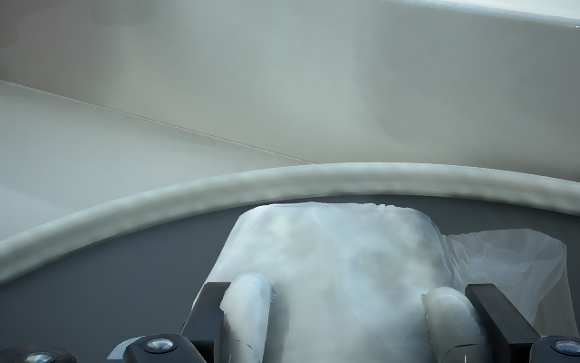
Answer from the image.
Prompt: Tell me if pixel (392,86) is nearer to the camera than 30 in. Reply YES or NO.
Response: YES

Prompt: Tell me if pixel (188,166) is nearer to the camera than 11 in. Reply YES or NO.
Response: NO

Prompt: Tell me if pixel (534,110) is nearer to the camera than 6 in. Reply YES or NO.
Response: NO

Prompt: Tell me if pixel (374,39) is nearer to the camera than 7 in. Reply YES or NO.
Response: NO

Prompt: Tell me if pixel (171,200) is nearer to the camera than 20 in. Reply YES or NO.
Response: YES

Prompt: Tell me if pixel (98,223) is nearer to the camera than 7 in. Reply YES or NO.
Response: NO

